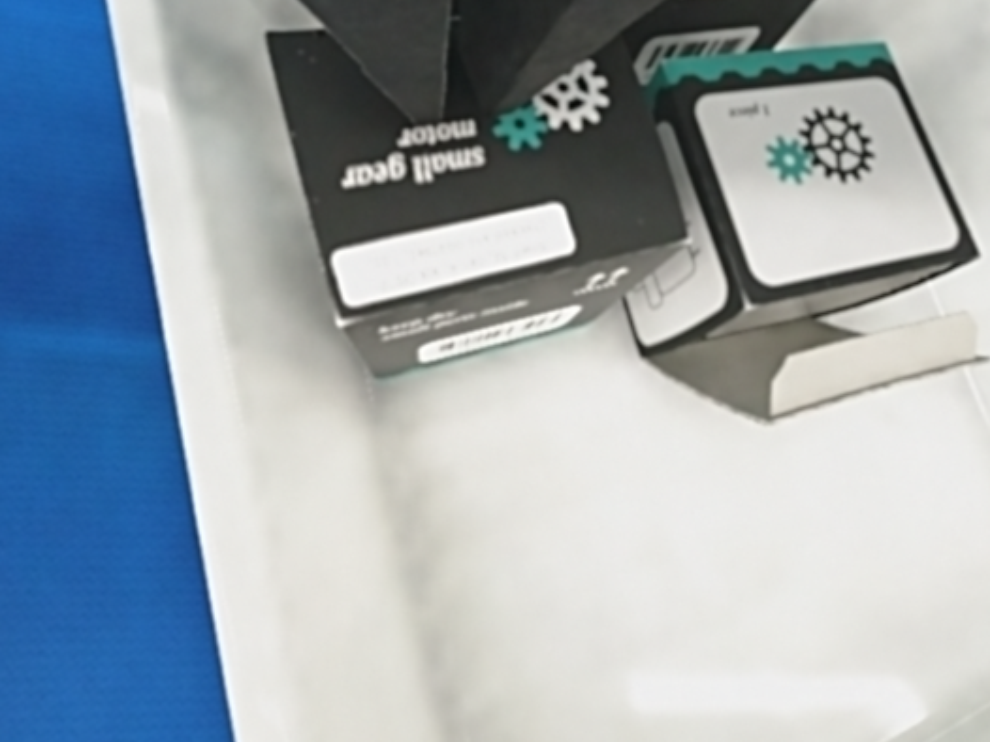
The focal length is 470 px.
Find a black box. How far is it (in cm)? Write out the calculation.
Location: (821, 136)
Opposite edges: (736, 52), (838, 402)
Size in the image = √((838 - 736)² + (402 - 52)²) = 365 px
Physical size ≈ 7.5 cm
Depth = focal length × physical size / size in the image = 470 × 7.5 / 365 = 9.7 cm
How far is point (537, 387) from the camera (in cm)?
12.5
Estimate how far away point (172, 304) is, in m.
0.08
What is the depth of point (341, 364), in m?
0.11
